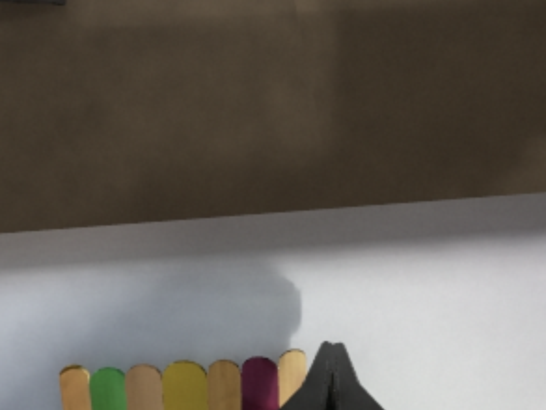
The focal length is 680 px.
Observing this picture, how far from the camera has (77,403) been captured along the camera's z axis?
23.8cm

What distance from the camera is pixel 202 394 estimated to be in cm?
23.3

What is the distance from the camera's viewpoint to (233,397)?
0.23 metres

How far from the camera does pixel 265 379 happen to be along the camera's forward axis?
230 mm

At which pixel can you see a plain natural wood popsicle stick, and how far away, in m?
(226, 396), 0.232 m

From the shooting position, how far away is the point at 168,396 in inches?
9.22

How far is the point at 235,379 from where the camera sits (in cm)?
23.1

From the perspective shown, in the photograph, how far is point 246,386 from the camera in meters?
0.23
